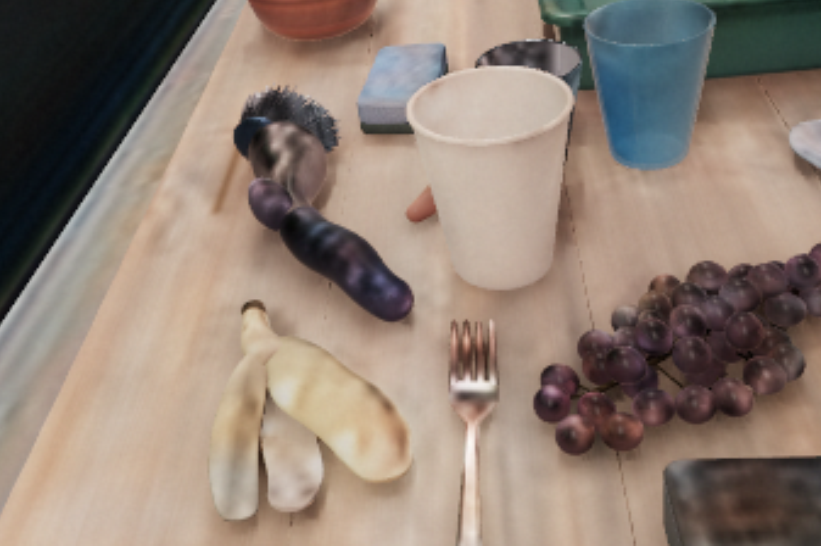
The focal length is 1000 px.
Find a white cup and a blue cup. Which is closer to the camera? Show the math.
White cup: at (503, 188), depth ≈ 53.3 cm
Blue cup: at (663, 93), depth ≈ 62.3 cm
Compare the depths: 53.3 < 62.3
Closer to the camera: white cup
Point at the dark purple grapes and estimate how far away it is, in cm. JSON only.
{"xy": [724, 303], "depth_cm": 49.3}
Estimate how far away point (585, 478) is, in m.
0.45
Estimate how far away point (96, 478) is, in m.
0.51
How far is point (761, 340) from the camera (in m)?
0.48
